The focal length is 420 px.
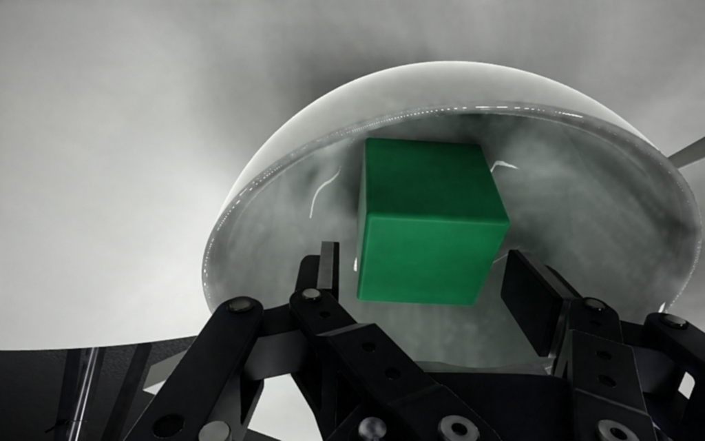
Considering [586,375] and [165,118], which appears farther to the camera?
[165,118]

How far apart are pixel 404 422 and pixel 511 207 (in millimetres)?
146

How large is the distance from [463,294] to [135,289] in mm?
217

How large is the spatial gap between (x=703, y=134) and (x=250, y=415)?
0.215m

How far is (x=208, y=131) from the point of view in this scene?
0.186 meters

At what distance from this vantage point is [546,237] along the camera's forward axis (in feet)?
0.610

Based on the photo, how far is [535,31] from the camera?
0.501 feet

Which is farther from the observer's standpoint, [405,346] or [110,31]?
[405,346]

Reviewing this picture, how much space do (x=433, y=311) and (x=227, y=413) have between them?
143 millimetres

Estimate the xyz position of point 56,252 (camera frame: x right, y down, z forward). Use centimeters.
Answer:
(-17.6, 1.9, 24.8)

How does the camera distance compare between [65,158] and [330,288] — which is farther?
[65,158]

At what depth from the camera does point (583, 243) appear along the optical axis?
6.63 inches

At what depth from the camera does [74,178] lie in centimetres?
20.6

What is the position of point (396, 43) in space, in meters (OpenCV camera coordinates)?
(0.017, -0.066, 0.156)

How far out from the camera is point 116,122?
0.599ft

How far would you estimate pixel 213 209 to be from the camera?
221 millimetres

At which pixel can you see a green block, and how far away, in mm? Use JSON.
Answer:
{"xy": [414, 200], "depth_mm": 147}

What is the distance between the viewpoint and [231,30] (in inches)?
6.05
